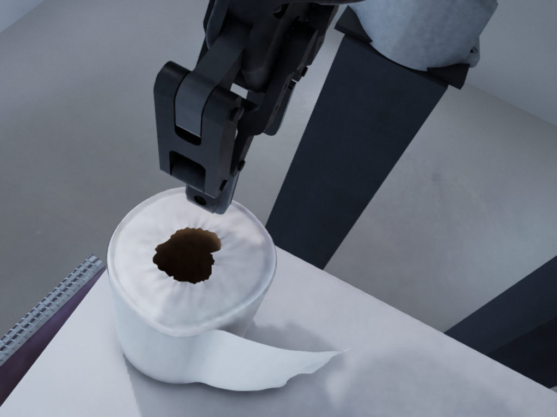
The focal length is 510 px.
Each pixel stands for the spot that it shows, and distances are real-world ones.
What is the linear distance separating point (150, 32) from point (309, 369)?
1.544 metres

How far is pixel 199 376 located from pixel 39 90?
4.301 feet

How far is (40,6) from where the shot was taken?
5.254ft

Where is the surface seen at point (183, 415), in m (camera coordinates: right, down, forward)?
(-0.065, 0.141, 0.347)

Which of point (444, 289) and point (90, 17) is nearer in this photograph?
point (444, 289)

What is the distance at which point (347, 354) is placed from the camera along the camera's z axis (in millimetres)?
398

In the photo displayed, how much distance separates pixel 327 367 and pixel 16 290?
948 millimetres

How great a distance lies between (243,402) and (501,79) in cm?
193.6

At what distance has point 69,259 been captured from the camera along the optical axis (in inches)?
46.43

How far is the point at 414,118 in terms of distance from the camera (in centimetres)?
66.3

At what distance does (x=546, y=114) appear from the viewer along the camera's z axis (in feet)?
6.263

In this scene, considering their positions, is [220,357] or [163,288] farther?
[220,357]

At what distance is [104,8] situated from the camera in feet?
5.454

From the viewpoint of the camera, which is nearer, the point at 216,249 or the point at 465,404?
the point at 216,249

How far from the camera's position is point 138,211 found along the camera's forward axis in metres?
0.304

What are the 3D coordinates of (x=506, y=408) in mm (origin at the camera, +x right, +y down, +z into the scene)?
(181, 159, 405)

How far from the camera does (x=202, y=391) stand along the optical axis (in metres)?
0.359
